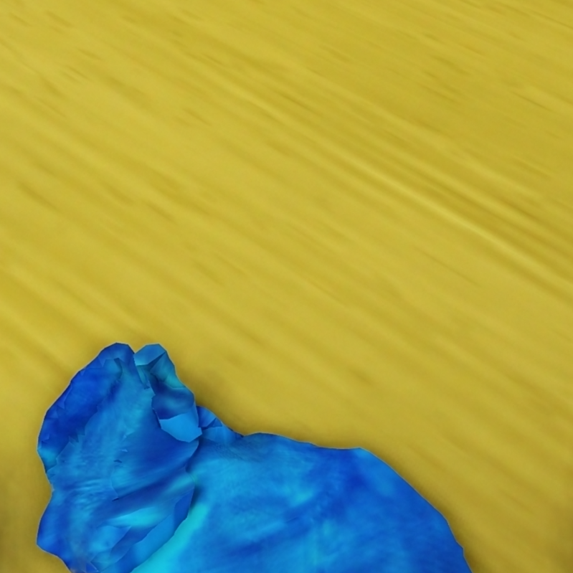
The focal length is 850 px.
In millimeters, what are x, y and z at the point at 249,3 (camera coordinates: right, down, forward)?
(-7, -57, 168)

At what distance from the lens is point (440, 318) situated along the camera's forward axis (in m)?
0.121

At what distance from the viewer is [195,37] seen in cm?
16.1

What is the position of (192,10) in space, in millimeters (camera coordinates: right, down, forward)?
(-19, -55, 167)

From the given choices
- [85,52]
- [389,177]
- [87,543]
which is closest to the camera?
[87,543]

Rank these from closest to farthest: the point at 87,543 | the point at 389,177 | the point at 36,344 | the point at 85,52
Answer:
the point at 87,543 < the point at 36,344 < the point at 389,177 < the point at 85,52

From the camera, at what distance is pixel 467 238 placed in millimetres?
130

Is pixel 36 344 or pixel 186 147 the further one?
pixel 186 147

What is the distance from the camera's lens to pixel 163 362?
0.300ft

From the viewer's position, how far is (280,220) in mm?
133

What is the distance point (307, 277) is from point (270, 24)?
63mm

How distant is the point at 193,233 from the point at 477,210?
4.5cm

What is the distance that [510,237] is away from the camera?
13.1 cm

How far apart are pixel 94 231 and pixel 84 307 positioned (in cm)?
1.5

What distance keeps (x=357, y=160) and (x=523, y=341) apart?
0.137ft

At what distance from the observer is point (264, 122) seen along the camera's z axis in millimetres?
147

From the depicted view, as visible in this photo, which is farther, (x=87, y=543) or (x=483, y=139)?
(x=483, y=139)

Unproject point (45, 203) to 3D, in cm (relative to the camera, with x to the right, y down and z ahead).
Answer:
(-3.8, -1.3, 13.5)

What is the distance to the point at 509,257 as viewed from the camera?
128 millimetres

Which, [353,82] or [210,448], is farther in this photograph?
[353,82]

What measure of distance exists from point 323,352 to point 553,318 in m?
0.033

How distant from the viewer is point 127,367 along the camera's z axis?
93mm

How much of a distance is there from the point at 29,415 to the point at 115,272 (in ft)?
0.083
